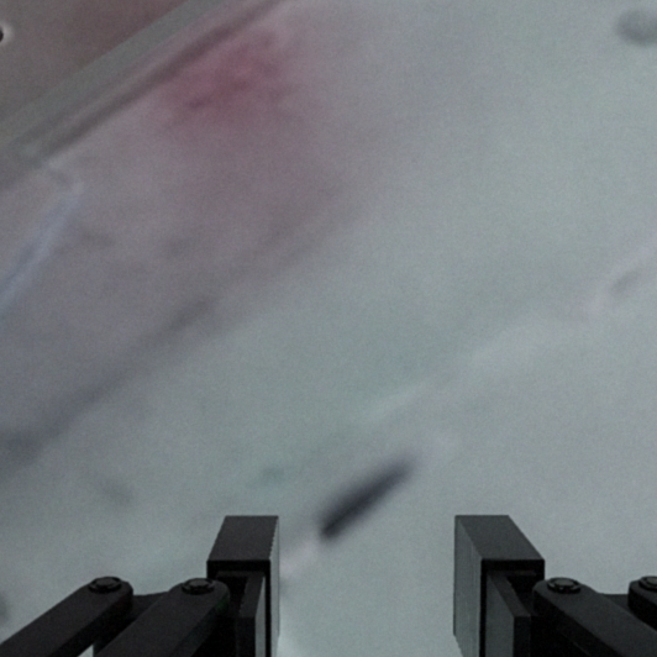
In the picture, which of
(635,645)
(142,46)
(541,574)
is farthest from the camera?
(142,46)

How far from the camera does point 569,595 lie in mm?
87

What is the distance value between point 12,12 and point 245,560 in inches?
6.86

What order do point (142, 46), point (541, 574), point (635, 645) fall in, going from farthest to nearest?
point (142, 46) → point (541, 574) → point (635, 645)

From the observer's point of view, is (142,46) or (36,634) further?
(142,46)

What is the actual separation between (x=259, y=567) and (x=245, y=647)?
14mm

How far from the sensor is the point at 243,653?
0.084 metres

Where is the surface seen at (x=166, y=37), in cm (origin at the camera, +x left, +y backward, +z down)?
(4.4, -21.9, -7.8)

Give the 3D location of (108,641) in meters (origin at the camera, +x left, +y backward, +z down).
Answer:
(0.025, -0.089, 0.035)

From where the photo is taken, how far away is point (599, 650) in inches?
3.01

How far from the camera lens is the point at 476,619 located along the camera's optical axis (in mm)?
102

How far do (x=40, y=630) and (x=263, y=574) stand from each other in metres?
0.028

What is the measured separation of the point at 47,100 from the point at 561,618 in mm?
180

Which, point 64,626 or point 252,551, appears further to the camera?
point 252,551

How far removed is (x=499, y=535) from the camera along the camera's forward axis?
108mm

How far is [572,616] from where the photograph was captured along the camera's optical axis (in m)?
0.082

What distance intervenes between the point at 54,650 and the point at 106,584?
14 mm

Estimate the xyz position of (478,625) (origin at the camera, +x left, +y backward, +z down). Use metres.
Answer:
(-0.019, -0.100, 0.037)

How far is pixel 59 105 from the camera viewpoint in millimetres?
212

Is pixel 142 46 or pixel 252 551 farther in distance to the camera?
pixel 142 46

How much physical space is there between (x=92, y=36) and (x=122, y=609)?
0.548 ft

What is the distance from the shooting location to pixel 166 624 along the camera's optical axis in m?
0.079

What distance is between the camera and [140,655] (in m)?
0.073
